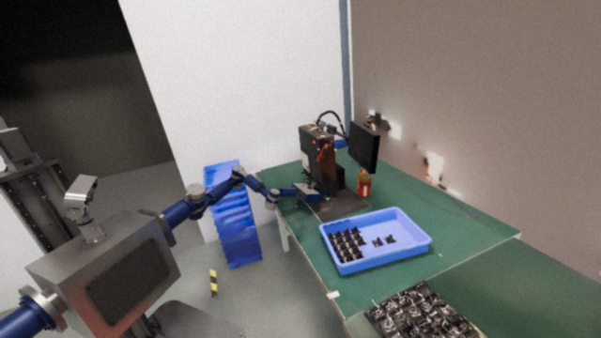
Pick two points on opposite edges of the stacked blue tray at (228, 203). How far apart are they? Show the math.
Physical span ~ 26.8 cm
Edge pixels: (210, 210), (246, 194)
Apparent span = sqrt((246 - 210)**2 + (210 - 194)**2) = 39 px
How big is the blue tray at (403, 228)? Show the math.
Physical span ~ 37.7 cm
Edge pixels: (329, 250), (418, 225)
Apparent span = sqrt((418 - 329)**2 + (250 - 225)**2) = 92 px
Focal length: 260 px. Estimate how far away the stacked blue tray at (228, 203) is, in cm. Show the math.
Distance = focal length * physical span / apparent span = 260 * 26.8 / 39 = 178.7 cm
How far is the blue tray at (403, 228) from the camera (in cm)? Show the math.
Distance = focal length * physical span / apparent span = 260 * 37.7 / 92 = 106.5 cm
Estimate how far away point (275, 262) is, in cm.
205.0
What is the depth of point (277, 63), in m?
2.032
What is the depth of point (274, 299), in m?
1.750
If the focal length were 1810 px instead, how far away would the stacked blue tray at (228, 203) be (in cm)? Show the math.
Distance = focal length * physical span / apparent span = 1810 * 26.8 / 39 = 1243.8 cm
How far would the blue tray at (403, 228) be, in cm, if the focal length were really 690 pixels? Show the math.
Distance = focal length * physical span / apparent span = 690 * 37.7 / 92 = 282.8 cm
